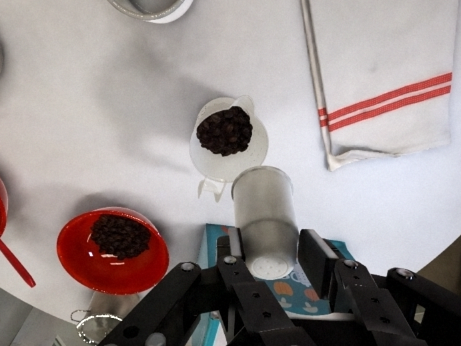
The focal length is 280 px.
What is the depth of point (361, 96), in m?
0.337
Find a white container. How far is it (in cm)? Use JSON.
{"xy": [269, 226], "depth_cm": 15.7}
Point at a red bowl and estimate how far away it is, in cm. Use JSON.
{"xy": [85, 258], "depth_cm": 44.6}
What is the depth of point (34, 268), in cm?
49.7
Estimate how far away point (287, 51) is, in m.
0.320
